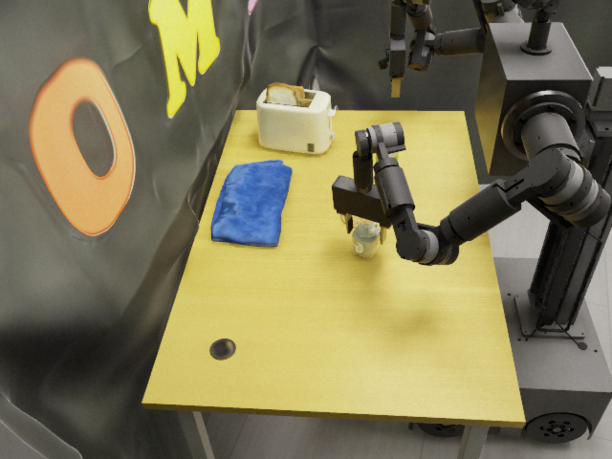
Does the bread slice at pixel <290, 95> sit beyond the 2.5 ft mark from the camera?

Yes

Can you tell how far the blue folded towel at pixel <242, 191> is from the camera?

Approximately 5.8 ft

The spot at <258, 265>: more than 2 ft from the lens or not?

Yes

